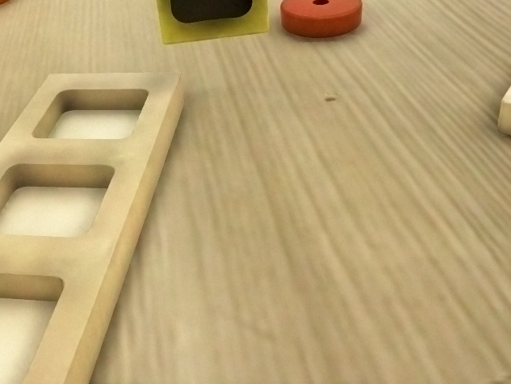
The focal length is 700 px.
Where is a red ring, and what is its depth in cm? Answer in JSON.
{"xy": [323, 21], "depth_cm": 30.7}
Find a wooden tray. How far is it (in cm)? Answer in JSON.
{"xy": [51, 304], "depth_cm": 18.1}
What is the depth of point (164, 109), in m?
0.244
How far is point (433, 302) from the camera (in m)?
0.173
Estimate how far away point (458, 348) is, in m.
0.160
